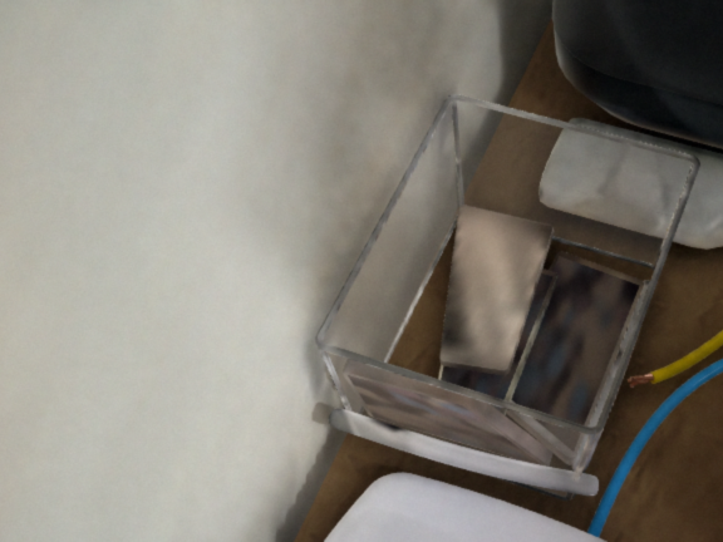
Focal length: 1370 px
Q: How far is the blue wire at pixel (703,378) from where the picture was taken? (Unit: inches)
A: 17.0 inches
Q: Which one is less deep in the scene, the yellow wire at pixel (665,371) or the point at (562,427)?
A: the point at (562,427)
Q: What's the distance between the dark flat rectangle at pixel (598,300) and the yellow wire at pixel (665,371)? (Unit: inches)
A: 1.4 inches
